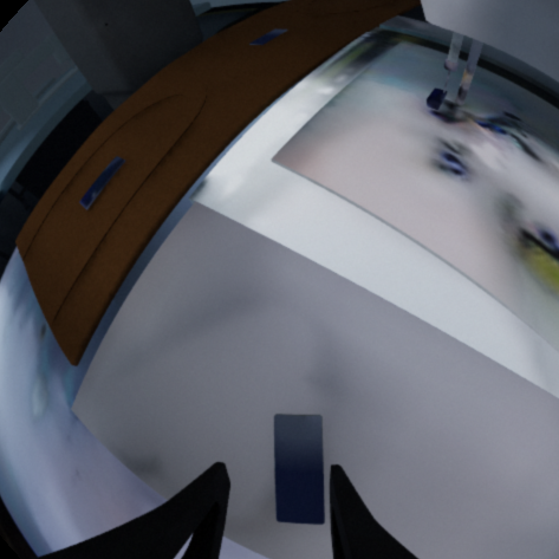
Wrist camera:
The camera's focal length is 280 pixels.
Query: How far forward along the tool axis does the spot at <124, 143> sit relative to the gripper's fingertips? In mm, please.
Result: 170 mm along the approach axis.
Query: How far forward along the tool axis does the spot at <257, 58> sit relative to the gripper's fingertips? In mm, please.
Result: 220 mm along the approach axis.
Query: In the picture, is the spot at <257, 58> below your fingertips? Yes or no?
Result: No.
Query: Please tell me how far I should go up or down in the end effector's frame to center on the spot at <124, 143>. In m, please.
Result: Move 0.180 m up.
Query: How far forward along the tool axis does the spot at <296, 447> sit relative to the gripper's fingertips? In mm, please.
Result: 27 mm along the approach axis.
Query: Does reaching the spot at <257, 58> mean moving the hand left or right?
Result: Left.
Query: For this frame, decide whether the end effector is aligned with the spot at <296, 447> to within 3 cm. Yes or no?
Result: Yes
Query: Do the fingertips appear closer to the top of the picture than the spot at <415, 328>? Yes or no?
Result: No.
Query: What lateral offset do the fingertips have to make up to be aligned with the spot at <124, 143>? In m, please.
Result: 0.178 m left.
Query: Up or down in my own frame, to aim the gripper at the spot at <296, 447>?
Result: Move the gripper down.
